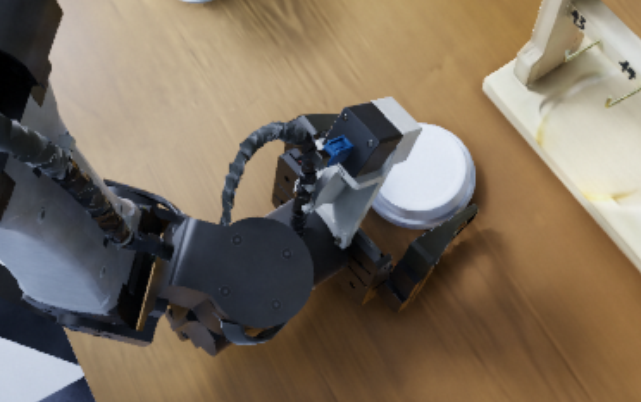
Measure the surface at <352, 285> to the surface at <464, 59>, straight line.
A: 101 millimetres
B: 24 millimetres
C: 49 millimetres
D: 205 millimetres
D

Checking: how far is the surface at <490, 182> from my camera right now?
A: 350 millimetres
B: 556 millimetres
B

what depth is the surface at <464, 59> at
A: 375 millimetres
B: 936 millimetres
C: 237 millimetres
D: 592 millimetres
D

whether the surface at <352, 285> is farther from the viewer than the surface at <143, 119>
A: Yes
B: No
B

The surface at <426, 121> is how far from the camera?
A: 839 millimetres
B: 577 millimetres
C: 398 millimetres
B

Quick check: how far is the surface at <143, 119> from the surface at <531, 320>?
A: 327 millimetres
B: 83 millimetres
C: 164 millimetres
D: 42 millimetres
A

What depth would a depth sensor at the camera report for the surface at <254, 166>?
A: 578 millimetres
B: 2639 millimetres
C: 271 millimetres
D: 1235 millimetres
A

